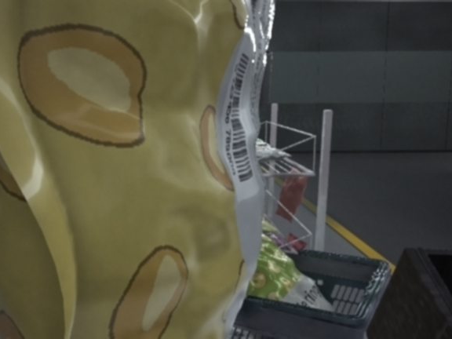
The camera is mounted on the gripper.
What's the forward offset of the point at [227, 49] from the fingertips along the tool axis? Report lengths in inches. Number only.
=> 0.9
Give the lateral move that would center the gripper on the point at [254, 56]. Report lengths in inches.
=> 1.2 right
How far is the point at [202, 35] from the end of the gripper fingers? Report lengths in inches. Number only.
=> 1.5
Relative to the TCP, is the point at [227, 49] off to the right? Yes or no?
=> yes
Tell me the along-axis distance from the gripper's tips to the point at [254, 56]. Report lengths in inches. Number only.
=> 2.2
